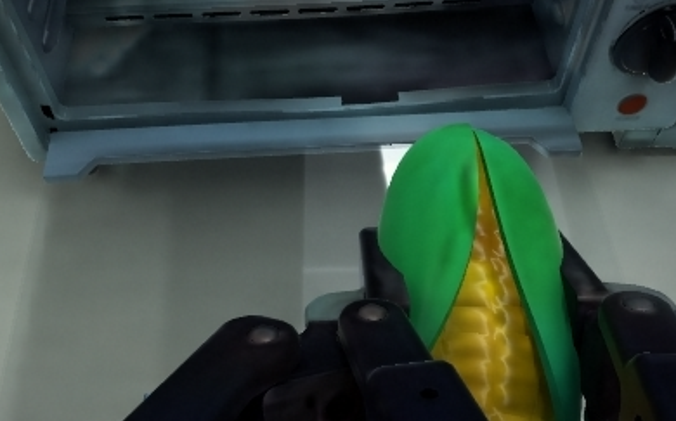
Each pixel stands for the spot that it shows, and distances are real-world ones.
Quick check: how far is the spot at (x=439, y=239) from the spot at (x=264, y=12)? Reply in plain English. The straight-line distance between the spot at (x=439, y=239) and the spot at (x=264, y=12) is 0.275 meters.
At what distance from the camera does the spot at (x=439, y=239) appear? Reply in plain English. As far as I can tell, the spot at (x=439, y=239) is 0.142 meters from the camera.
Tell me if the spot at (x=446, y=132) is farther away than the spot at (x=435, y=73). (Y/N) N.
